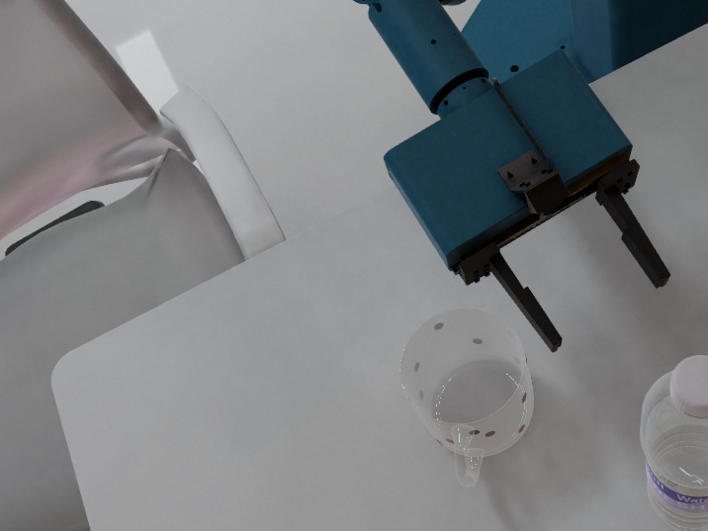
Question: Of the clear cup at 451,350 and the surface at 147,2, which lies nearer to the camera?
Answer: the clear cup at 451,350

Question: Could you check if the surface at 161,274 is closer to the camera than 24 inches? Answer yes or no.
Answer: no

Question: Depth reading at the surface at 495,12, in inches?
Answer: 61.2 inches

